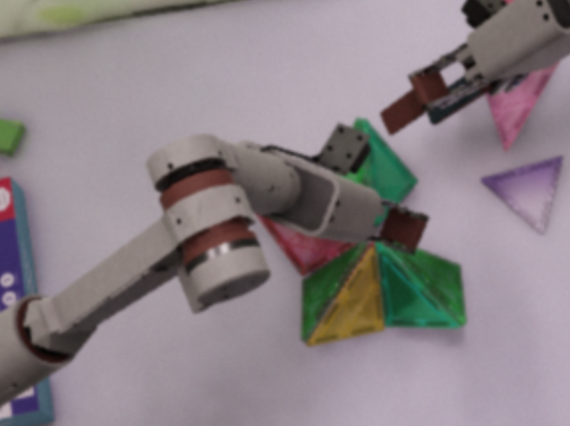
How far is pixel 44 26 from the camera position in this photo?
1409 mm

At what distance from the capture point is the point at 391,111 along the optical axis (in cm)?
121.7

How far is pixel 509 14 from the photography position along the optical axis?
109.6cm

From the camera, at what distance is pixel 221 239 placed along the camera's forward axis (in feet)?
2.817

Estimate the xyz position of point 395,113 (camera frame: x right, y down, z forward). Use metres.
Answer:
(0.089, -0.080, 1.214)

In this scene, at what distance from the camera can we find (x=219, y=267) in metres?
0.855

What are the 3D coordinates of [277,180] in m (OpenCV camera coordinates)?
(-0.005, -0.021, 0.963)

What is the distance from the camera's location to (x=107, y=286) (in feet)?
3.007

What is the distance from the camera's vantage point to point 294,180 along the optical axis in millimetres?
996

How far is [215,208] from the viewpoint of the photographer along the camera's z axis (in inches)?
33.98
